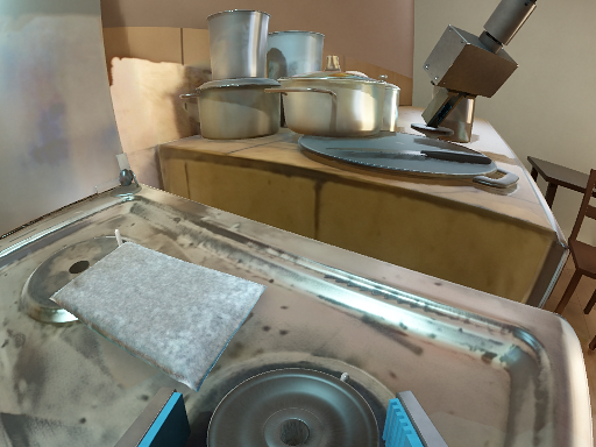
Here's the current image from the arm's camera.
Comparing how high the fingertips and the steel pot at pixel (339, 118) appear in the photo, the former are lower.
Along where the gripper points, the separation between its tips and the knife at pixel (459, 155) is 26.0 centimetres.
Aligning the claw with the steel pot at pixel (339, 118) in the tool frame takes 6.9 centimetres to the right and 22.3 centimetres up.
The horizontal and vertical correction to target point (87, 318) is 12.5 centimetres to the left and 1.2 centimetres up.
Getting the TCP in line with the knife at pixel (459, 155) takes 22.2 centimetres to the right and 15.3 centimetres up.
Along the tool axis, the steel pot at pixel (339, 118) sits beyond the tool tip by 35.3 centimetres.
